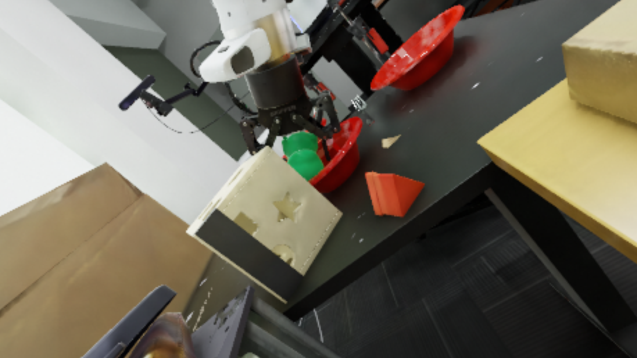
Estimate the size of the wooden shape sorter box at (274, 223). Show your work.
Physical span ≈ 15.9 cm
Opposite edges: (223, 186), (317, 254)
Apparent span = √((317 - 223)² + (254 - 186)²) = 116 px
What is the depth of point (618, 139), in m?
0.147
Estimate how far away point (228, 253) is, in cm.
31.8
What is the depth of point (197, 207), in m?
1.762
